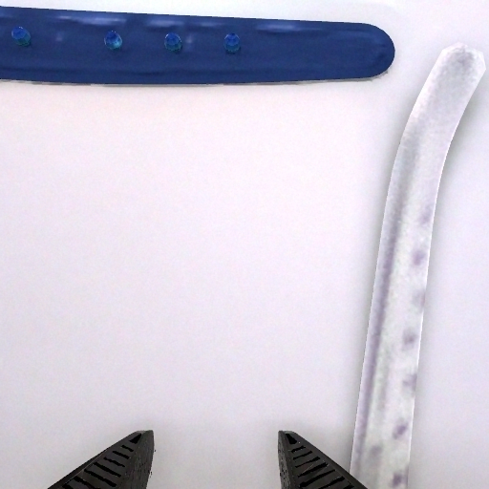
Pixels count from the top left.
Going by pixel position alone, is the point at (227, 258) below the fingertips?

no

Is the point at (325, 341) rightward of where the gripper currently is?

yes

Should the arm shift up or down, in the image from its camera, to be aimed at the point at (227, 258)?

up

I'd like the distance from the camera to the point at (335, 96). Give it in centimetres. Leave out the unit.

20.7

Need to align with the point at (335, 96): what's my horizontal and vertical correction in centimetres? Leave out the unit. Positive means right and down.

5.7, -10.7

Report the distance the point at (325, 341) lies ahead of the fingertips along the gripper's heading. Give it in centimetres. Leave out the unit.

4.4

